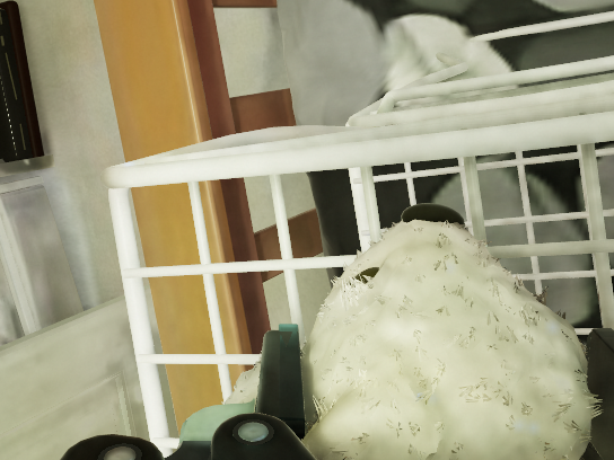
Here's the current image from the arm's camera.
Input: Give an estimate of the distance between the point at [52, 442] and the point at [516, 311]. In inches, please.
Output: 55.3 in
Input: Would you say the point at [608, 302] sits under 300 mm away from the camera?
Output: Yes
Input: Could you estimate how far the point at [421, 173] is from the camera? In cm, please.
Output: 39.9 cm
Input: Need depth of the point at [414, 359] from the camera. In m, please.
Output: 0.132 m
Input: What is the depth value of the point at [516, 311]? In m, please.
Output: 0.148 m
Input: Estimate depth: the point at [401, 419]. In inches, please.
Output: 4.9 in
